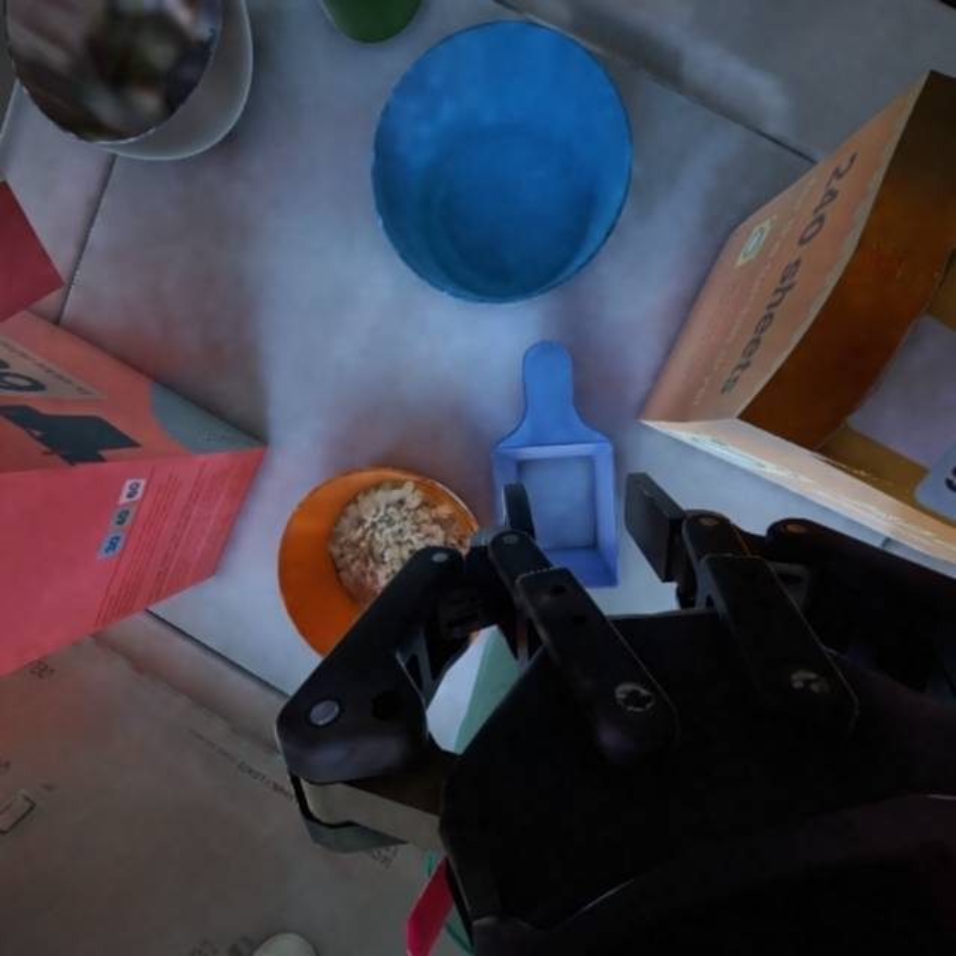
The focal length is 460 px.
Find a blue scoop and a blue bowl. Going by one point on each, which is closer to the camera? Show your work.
Blue scoop: at (550, 369), depth ≈ 23.0 cm
Blue bowl: at (483, 188), depth ≈ 25.5 cm
Compare the depths: 23.0 < 25.5
Closer: blue scoop
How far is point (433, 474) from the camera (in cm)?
28.4
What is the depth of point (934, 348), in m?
0.12
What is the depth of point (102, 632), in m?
0.33
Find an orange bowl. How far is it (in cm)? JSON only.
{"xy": [308, 531], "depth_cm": 26.6}
